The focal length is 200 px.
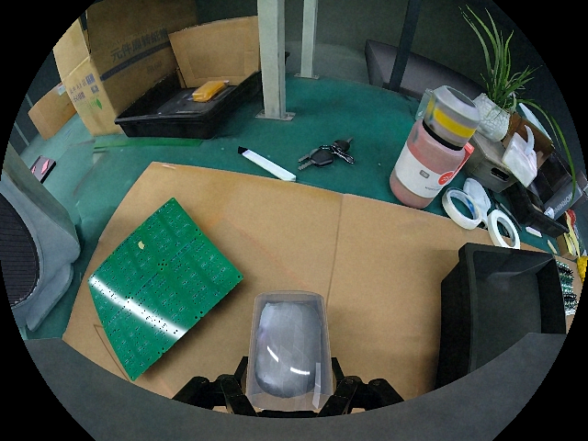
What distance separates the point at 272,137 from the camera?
0.401 meters

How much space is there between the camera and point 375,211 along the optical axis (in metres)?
0.296

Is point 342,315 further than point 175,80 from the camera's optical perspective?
No

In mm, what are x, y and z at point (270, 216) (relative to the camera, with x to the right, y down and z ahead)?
(-33, -6, 287)

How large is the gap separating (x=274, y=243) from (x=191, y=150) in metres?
0.290

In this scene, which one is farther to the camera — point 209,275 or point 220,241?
point 220,241

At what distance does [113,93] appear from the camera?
34.1cm

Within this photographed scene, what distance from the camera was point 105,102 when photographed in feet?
1.123

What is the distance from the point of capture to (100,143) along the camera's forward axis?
441 millimetres

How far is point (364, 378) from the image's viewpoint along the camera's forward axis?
17.4cm

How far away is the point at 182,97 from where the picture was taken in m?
0.542

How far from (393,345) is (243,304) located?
0.189 m

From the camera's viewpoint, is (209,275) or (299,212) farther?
(299,212)

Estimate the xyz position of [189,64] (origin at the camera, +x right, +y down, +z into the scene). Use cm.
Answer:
(-36.8, -55.0, 50.7)

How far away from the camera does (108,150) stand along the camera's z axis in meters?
0.412

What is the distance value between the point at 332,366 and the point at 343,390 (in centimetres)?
3.7

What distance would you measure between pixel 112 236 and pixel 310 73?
75.5 cm
